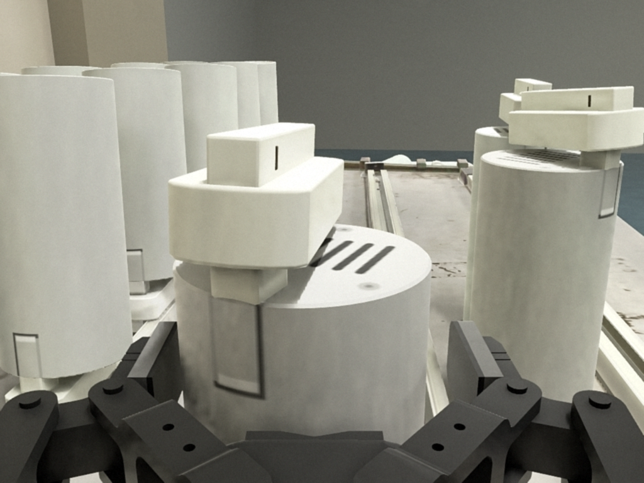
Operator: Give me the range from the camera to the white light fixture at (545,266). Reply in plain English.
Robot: It's 12.9 inches away.
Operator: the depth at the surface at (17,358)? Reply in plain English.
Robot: Approximately 13.4 inches.
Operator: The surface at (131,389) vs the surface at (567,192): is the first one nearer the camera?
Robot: yep
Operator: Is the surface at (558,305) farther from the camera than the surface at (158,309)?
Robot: nope
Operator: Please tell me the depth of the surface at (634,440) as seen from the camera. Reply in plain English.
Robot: Close to 5.3 inches.
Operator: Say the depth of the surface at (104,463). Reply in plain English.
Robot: 6.0 inches or so.
